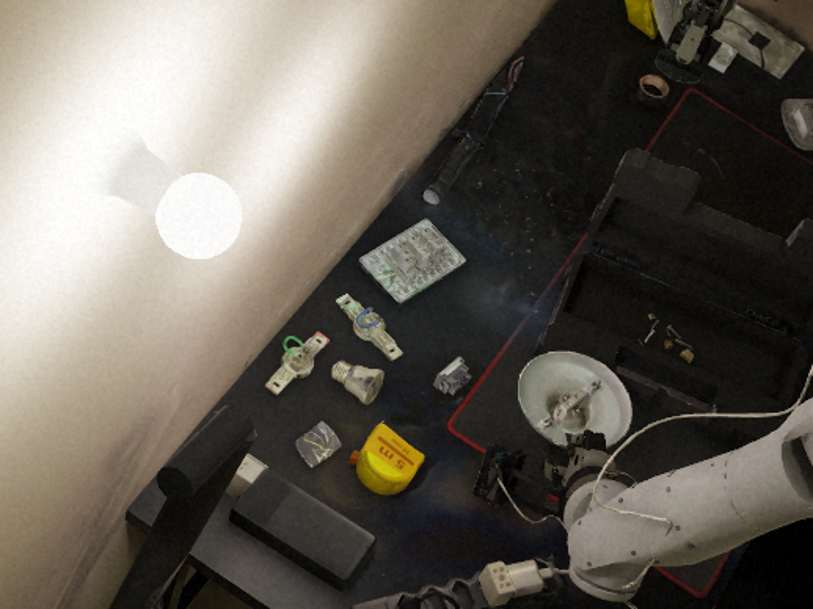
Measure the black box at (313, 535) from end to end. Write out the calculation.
Physical span ≈ 15.2 cm
Endpoints: (245, 492), (361, 566)
Span in the image = √((361 - 245)² + (566 - 492)²) = 138 px
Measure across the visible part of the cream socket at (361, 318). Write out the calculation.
Physical span ≈ 10.4 cm
Endpoints: (340, 297), (399, 356)
Span in the image = √((399 - 340)² + (356 - 297)²) = 83 px
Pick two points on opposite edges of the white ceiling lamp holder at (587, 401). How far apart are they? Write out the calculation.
Physical span ≈ 13.9 cm
Endpoints: (517, 400), (630, 400)
Span in the image = 630 - 517 = 113 px
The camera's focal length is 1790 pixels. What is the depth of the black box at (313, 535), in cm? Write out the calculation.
Depth = focal length × physical span / span in the image = 1790 × 15.2 / 138 = 197.2 cm
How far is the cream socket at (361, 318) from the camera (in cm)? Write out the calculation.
Depth = focal length × physical span / span in the image = 1790 × 10.4 / 83 = 224.3 cm
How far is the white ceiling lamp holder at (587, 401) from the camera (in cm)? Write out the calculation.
Depth = focal length × physical span / span in the image = 1790 × 13.9 / 113 = 220.2 cm
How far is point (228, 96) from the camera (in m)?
1.425
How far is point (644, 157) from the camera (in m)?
2.116
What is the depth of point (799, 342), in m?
2.247
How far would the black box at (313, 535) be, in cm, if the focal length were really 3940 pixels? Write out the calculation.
Depth = focal length × physical span / span in the image = 3940 × 15.2 / 138 = 434.0 cm
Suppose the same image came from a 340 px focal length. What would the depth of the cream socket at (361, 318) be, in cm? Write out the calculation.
Depth = focal length × physical span / span in the image = 340 × 10.4 / 83 = 42.6 cm
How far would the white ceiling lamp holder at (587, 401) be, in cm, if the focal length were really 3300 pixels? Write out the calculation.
Depth = focal length × physical span / span in the image = 3300 × 13.9 / 113 = 405.9 cm
